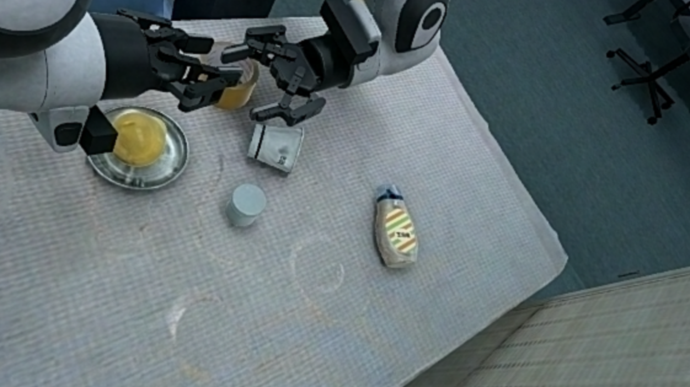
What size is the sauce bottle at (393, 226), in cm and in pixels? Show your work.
Actual size ≈ 12.7 cm
Edges: (385, 194), (404, 267)
Apparent size = √((404 − 385)² + (267 − 194)²) = 75 px
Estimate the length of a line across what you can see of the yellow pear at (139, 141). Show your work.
Actual size ≈ 7.1 cm
Edges: (139, 113), (139, 166)
Apparent size = 166 − 113 = 53 px
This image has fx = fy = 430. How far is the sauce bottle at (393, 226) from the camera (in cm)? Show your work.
Distance from the camera = focal length × actual size / apparent size = 430 × 12.7 / 75 = 72.8 cm
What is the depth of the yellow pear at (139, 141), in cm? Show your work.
Distance from the camera = focal length × actual size / apparent size = 430 × 7.1 / 53 = 57.6 cm
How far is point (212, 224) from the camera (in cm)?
62.4
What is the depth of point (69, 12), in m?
0.23
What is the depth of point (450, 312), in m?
0.74
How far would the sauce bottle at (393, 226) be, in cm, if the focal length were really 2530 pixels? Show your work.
Distance from the camera = focal length × actual size / apparent size = 2530 × 12.7 / 75 = 428.4 cm
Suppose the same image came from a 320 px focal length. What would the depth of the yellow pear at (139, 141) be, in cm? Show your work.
Distance from the camera = focal length × actual size / apparent size = 320 × 7.1 / 53 = 42.9 cm
